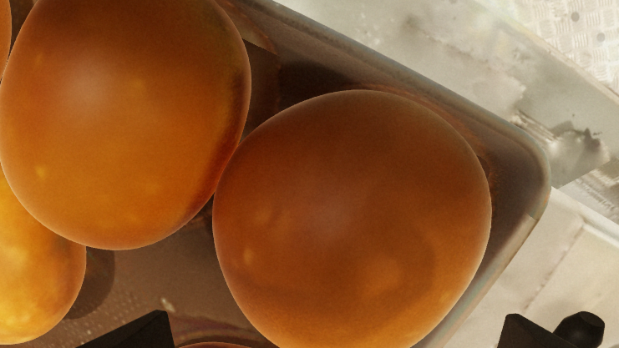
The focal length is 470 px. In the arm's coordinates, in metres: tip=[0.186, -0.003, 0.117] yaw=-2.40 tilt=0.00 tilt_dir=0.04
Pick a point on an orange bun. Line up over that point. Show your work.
Orange bun: pixel (339, 179)
Where the gripper would land: (337, 289)
Offset right in the image ≈ -0.001 m
Offset up in the image ≈ 0.029 m
Image right, in the arm's axes = (cos(yaw), sin(yaw)) = (cos(-2.40), sin(-2.40)) = (-0.737, -0.675)
Image up, in the arm's axes = (-sin(yaw), cos(yaw)) = (0.675, -0.737)
Move = offset right × image right + offset up × image up = -0.001 × (-0.737, -0.675) + 0.029 × (0.675, -0.737) = (0.020, -0.021) m
Target = tip + move = (0.186, -0.003) + (0.020, -0.021) = (0.206, -0.024) m
Length of the move = √(0.020² + (-0.021)²) = 0.029 m
Already lined up (within 0.02 m)? 0.029 ≥ 0.02, so no
